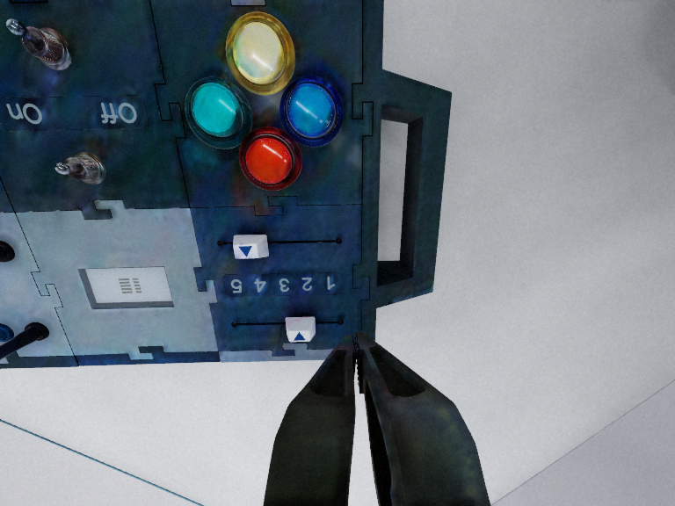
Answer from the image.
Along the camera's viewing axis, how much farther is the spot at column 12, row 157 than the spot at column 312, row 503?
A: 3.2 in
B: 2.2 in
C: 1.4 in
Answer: A
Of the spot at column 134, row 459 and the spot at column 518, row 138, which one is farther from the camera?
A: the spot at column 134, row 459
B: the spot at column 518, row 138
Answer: A
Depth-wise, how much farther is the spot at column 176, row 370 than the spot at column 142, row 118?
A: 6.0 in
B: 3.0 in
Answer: A
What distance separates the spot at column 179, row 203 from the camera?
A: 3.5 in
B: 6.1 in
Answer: B
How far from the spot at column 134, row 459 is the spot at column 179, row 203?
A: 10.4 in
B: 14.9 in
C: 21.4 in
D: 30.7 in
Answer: B
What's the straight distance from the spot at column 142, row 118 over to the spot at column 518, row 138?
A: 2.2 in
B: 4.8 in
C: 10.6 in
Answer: C
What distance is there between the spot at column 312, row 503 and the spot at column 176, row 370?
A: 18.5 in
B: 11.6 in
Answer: B
